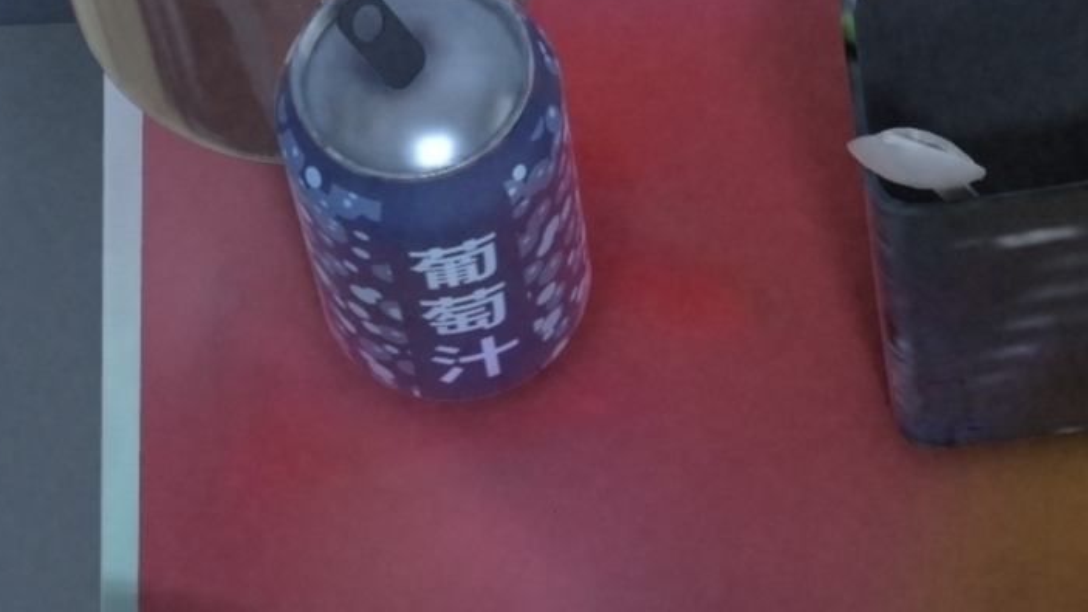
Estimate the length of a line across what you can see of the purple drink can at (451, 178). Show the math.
True size ≈ 6.3 cm
Opposite edges: (295, 205), (573, 158)
Size in pixels = sqrt((573 - 295)^2 + (205 - 158)^2) = 282 px
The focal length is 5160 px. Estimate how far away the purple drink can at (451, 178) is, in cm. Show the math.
Distance from the camera = focal length * true size / size in pixels = 5160 * 6.3 / 282 = 115.3 cm
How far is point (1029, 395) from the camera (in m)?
1.173
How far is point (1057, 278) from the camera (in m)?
1.121
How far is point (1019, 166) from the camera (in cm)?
120.1
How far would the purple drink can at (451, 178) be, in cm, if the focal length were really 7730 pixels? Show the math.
Distance from the camera = focal length * true size / size in pixels = 7730 * 6.3 / 282 = 172.7 cm
